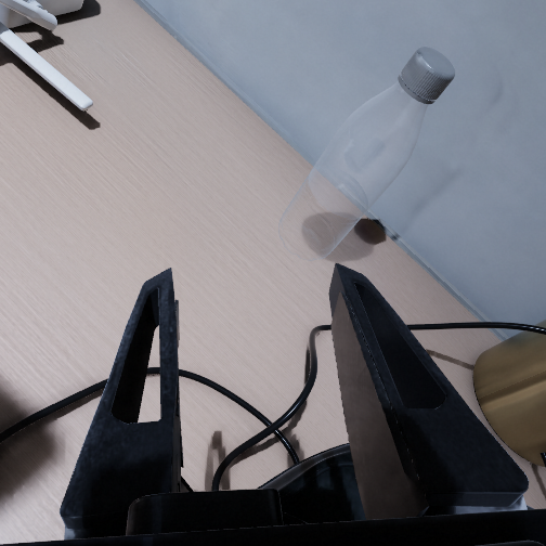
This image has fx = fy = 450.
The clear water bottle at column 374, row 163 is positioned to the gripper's right.
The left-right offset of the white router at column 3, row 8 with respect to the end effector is 18.9 cm left.
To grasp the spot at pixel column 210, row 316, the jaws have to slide left.
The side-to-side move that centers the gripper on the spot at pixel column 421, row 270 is 21.1 cm right.
